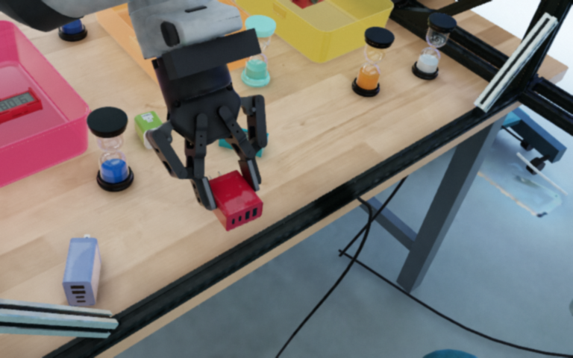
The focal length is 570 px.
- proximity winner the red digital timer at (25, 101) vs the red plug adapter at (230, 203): red plug adapter
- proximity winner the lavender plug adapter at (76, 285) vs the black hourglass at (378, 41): lavender plug adapter
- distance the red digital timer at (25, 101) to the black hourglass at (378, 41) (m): 0.510
